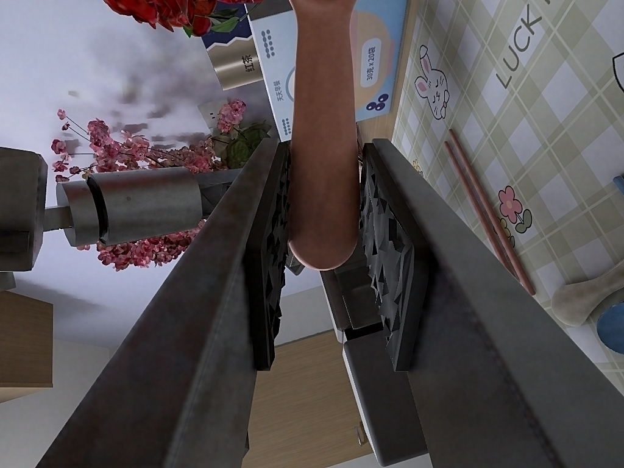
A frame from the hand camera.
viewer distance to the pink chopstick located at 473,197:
0.46 metres
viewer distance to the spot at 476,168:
0.44 metres
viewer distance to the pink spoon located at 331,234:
0.09 metres
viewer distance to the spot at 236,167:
1.05 metres
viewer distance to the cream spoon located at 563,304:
0.33 metres
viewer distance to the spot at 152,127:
1.04 metres
